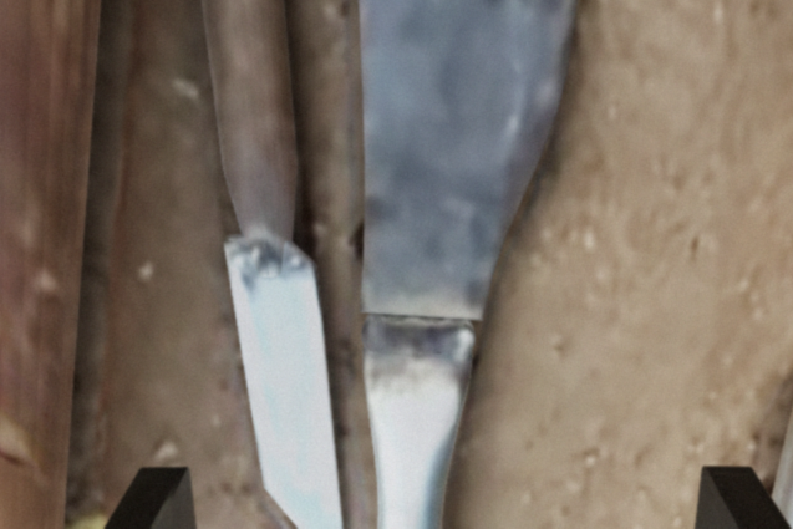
Q: lateral offset of the spot at pixel (525,433) from the end effector's fingertips. Use a full sentence.
A: With respect to the gripper tips, the lateral displacement of the spot at pixel (525,433) is 4 cm to the right.
Q: Current distance from fingertips to the spot at pixel (625,224)? Use a full sentence.
A: Distance from the claw tips to the spot at pixel (625,224) is estimated at 17 cm.
Q: You're looking through the wrist camera. How would you move to aim straight at the spot at pixel (197,193)? Use a full sentence.
A: In the plane at right angles to the fingers, the tool must move to align with the spot at pixel (197,193) by 9 cm to the left and 1 cm up.
Q: After going 20 cm forward, am I still short of the spot at pixel (525,433)? (Y/N)
A: N
Q: how far is the spot at pixel (197,193) in front of gripper along the direction its pointing
Use a full sentence.
A: Along where the gripper points, the separation between its tips and the spot at pixel (197,193) is 15 cm.
